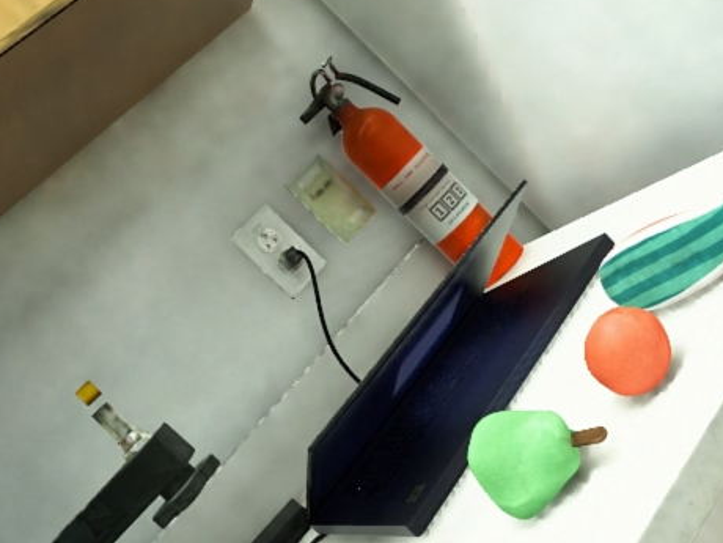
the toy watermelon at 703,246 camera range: 50 cm
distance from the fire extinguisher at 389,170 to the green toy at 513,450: 58 cm
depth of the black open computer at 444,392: 75 cm
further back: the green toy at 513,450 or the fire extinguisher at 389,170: The fire extinguisher
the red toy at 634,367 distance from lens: 45 cm
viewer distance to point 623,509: 40 cm
